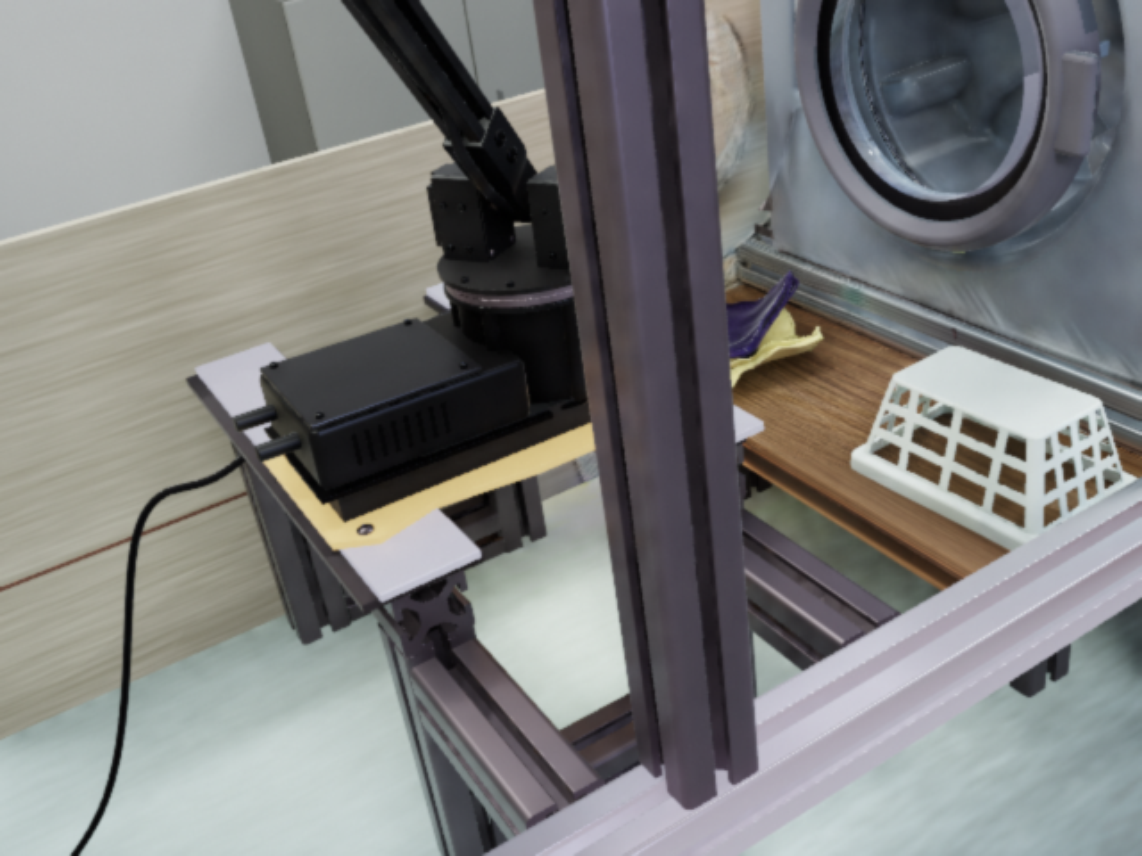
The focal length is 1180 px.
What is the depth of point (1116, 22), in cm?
77.6
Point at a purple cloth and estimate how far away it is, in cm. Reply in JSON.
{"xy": [743, 321], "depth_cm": 92.7}
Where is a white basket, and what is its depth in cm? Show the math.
Position in the image: (987, 382)
Edges: (963, 525), (1039, 376)
Apparent span = √((1039 - 963)² + (525 - 376)²) = 167 px
True span ≈ 10.1 cm
Distance from the camera = focal length × true span / apparent span = 1180 × 10.1 / 167 = 71.4 cm
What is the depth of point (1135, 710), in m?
0.724
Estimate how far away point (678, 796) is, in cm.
49.0
